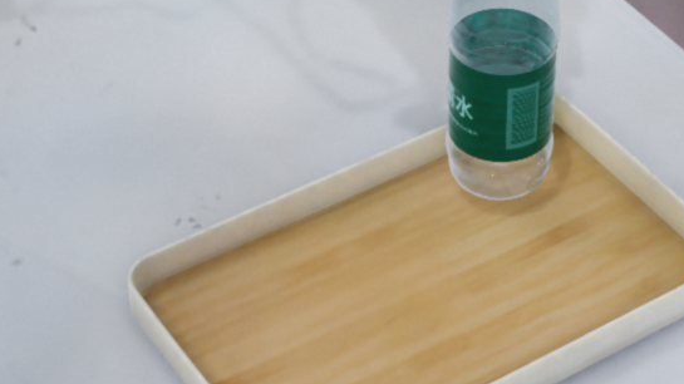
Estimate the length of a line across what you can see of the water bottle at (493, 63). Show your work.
Actual size ≈ 6.0 cm
Edges: (448, 63), (555, 64)
Size in the image = √((555 − 448)² + (64 − 63)²) = 107 px
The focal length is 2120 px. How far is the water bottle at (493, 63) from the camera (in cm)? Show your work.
Depth = focal length × actual size ÷ size in the image = 2120 × 6.0 ÷ 107 = 118.9 cm
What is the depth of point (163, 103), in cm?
132.4
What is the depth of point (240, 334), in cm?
115.9
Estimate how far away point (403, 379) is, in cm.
113.6
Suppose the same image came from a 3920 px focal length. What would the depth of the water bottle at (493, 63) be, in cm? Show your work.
Depth = focal length × actual size ÷ size in the image = 3920 × 6.0 ÷ 107 = 219.8 cm
